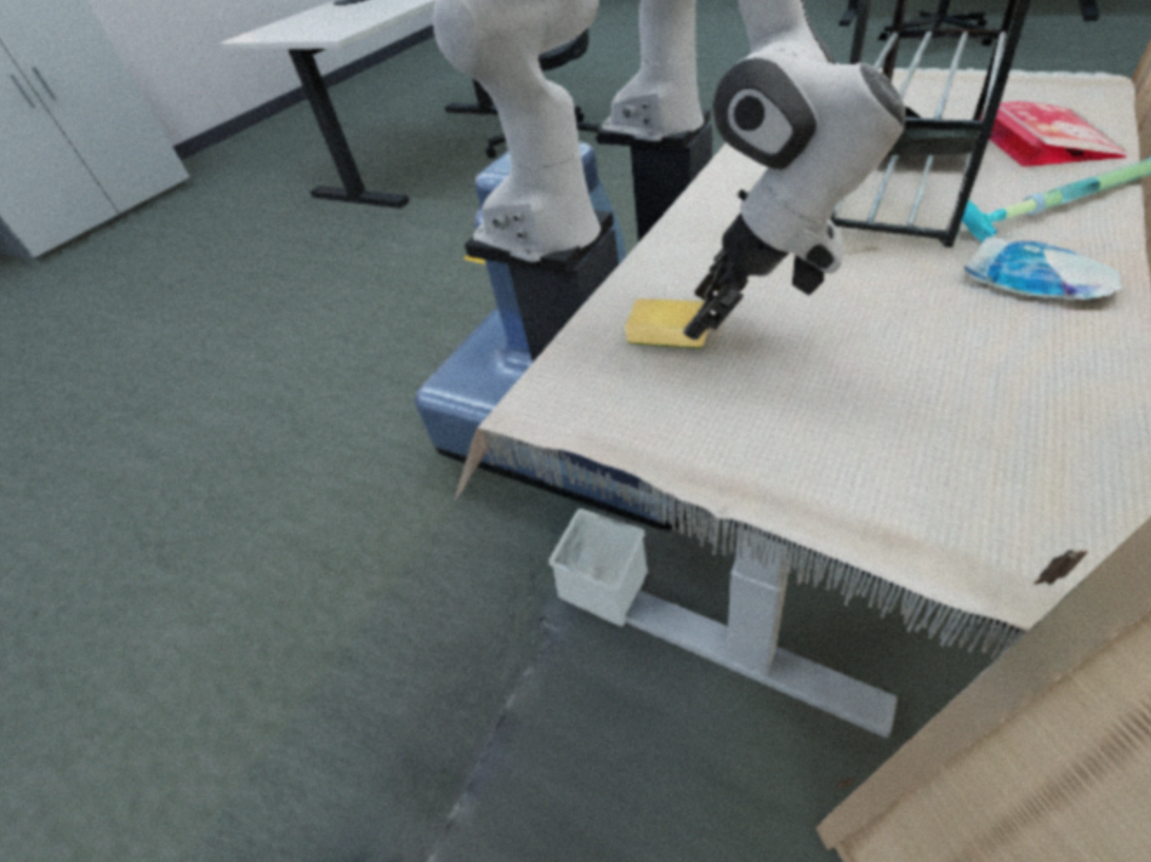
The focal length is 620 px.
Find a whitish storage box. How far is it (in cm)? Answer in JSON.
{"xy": [598, 542], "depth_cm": 142.3}
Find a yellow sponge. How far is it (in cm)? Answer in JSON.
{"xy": [653, 323], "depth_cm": 82.8}
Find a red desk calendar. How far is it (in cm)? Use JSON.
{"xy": [1050, 138], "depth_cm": 104.9}
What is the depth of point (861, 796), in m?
0.825
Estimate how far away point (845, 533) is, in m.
0.600
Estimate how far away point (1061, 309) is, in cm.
79.7
